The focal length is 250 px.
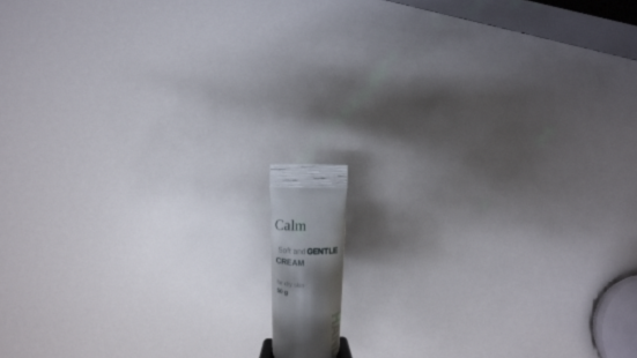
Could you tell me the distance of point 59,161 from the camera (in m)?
0.186

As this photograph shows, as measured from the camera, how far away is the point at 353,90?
0.203 metres

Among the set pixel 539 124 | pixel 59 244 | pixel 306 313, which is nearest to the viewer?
pixel 306 313

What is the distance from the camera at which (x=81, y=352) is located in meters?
0.183

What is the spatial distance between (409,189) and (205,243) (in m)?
0.164

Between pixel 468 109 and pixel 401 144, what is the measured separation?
0.201 ft

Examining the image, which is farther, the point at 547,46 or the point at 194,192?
the point at 547,46

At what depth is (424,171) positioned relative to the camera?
0.669 ft

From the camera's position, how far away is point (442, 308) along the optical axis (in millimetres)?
201

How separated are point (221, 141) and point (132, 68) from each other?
0.093 m

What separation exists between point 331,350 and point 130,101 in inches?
8.71

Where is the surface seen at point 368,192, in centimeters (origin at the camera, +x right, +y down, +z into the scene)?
(3.8, 1.0, 20.1)

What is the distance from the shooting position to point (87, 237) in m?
0.186

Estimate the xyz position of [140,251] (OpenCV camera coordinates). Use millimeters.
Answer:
(-138, 56, 188)

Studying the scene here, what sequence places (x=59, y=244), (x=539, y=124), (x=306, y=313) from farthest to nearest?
(x=539, y=124), (x=59, y=244), (x=306, y=313)

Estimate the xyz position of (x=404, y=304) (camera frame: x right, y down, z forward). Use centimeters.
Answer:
(6.4, 9.6, 19.9)

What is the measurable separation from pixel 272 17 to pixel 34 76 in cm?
19.6

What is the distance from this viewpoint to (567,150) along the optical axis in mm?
212

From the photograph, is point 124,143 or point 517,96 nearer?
point 124,143

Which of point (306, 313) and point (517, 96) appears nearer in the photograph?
point (306, 313)

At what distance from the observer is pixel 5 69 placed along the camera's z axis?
185 millimetres

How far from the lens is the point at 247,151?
0.196 metres

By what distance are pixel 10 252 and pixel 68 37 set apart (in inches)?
6.87
